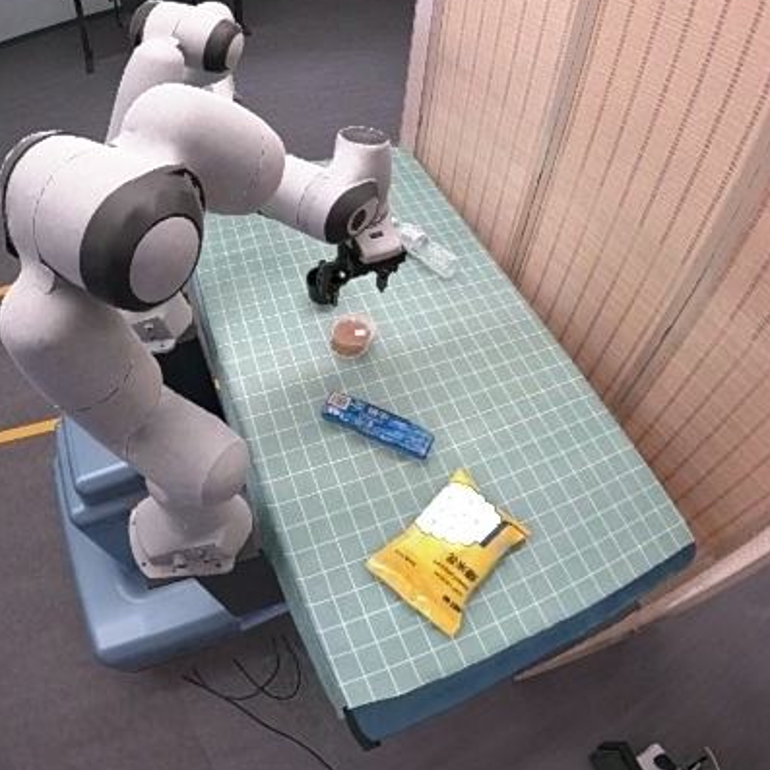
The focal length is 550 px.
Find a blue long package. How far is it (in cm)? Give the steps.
Position in the image: (398, 427)
Edge pixels: (324, 401), (430, 447)
Size in pixels = √((430 − 324)² + (447 − 401)²) = 116 px
True size ≈ 21.5 cm
Distance from the camera = focal length × true size ÷ size in pixels = 550 × 21.5 ÷ 116 = 101.9 cm
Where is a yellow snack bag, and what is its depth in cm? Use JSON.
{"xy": [460, 545], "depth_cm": 83.6}
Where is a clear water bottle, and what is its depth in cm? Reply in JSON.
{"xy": [429, 251], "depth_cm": 130.1}
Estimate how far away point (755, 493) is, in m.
1.007
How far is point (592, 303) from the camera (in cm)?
127.2
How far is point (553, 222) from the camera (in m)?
1.295
